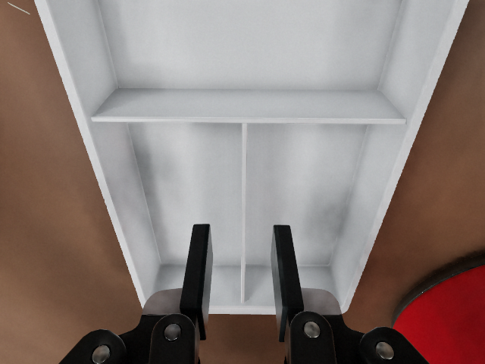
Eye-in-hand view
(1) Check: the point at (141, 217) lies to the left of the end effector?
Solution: Yep.
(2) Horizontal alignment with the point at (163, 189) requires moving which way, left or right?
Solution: left
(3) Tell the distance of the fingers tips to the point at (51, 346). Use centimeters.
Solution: 32.0
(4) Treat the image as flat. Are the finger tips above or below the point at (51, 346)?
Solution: Above.
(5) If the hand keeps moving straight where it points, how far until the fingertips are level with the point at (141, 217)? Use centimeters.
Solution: 5.3
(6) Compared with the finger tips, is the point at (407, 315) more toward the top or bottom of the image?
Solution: Bottom.
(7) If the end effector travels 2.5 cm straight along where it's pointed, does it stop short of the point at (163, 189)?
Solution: Yep.
